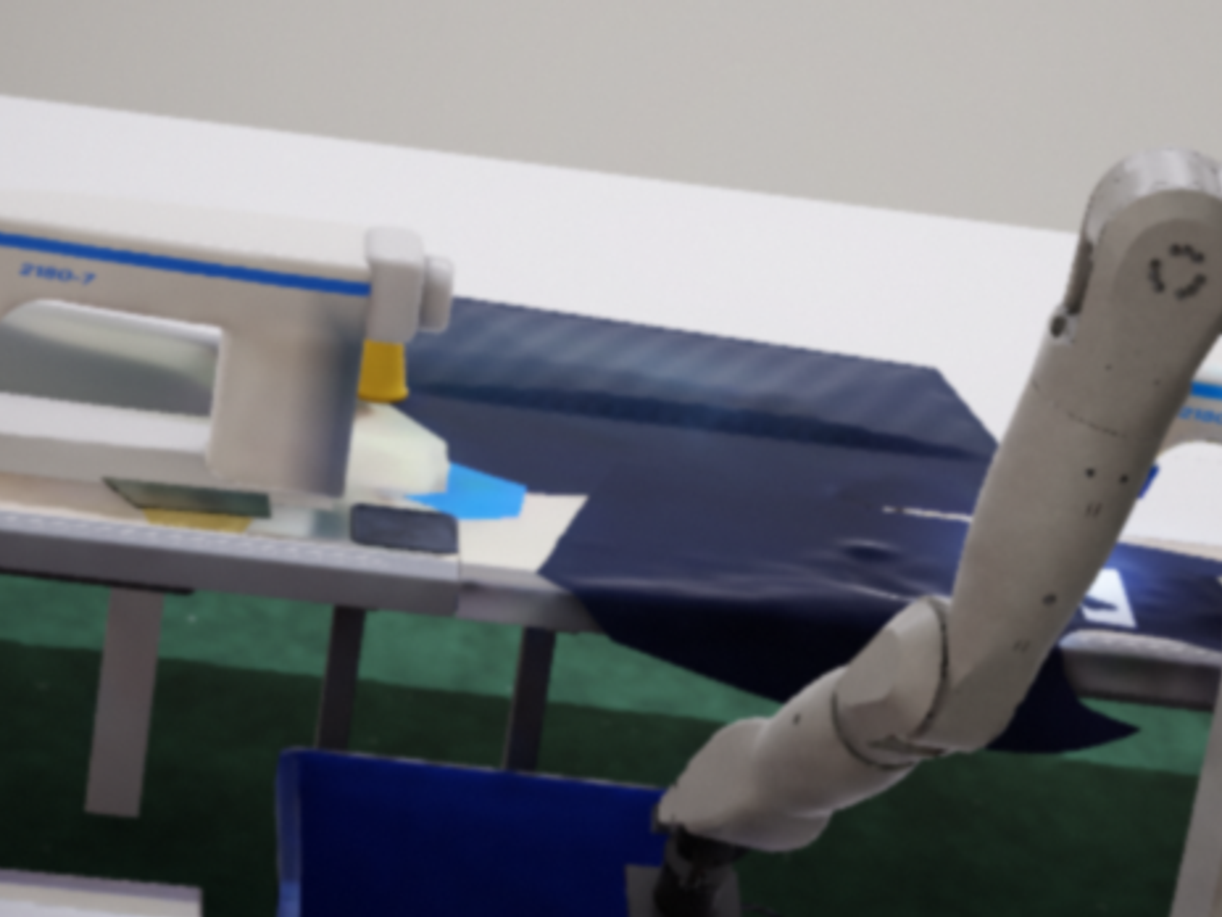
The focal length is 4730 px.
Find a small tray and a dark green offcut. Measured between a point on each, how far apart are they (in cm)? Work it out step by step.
Small tray: at (396, 533), depth ≈ 437.9 cm
Dark green offcut: at (183, 496), depth ≈ 437.2 cm
Offset across the image ≈ 20.0 cm
Depth offset = 437.9 − 437.2 = 0.7 cm
Total distance = √(offset across the image² + depth offset²) = √(20.0² + 0.7²) = 20.0 cm
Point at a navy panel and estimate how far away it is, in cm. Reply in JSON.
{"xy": [641, 388], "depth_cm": 479.3}
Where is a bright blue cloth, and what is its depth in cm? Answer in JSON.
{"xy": [483, 496], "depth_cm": 449.7}
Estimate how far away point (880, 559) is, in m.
4.514
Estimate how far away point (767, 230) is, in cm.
538.3
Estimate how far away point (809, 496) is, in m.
4.637
